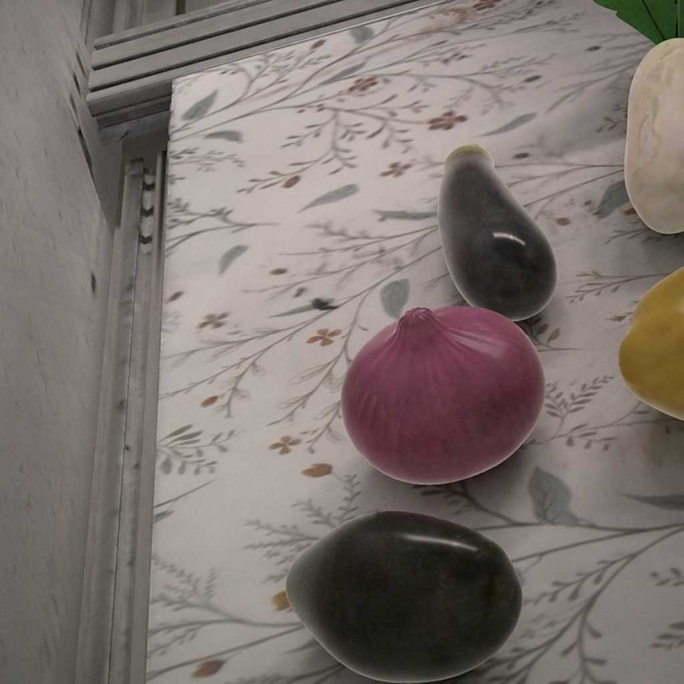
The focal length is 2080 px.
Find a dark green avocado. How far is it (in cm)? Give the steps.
Position in the image: (385, 596)
Edges: (382, 680), (423, 514)
Apparent size = sqrt((423 - 382)^2 + (680 - 514)^2) = 171 px
Actual size ≈ 5.5 cm
Depth = focal length * actual size / apparent size = 2080 * 5.5 / 171 = 66.9 cm
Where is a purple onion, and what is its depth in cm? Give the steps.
Position in the image: (479, 380)
Edges: (360, 453), (526, 335)
Apparent size = sqrt((526 - 360)^2 + (453 - 335)^2) = 204 px
Actual size ≈ 7.5 cm
Depth = focal length * actual size / apparent size = 2080 * 7.5 / 204 = 76.5 cm
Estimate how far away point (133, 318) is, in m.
1.043
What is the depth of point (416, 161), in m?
1.001
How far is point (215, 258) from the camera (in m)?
0.974
